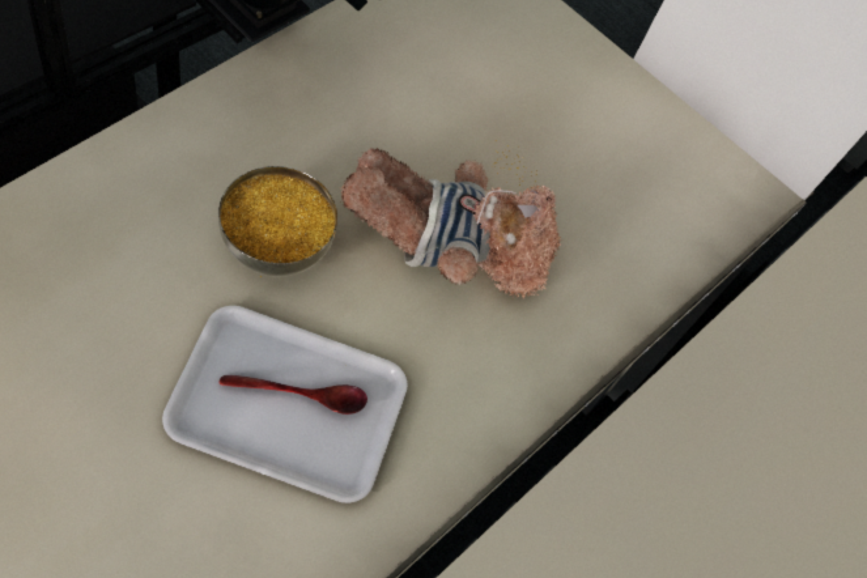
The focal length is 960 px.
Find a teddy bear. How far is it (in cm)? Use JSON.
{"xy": [451, 216], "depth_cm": 121.4}
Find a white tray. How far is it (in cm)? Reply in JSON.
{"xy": [297, 453], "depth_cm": 113.6}
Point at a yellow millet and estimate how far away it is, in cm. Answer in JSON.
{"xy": [277, 215], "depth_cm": 122.2}
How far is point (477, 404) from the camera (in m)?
1.200
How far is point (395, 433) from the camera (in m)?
1.168
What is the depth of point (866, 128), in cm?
128.6
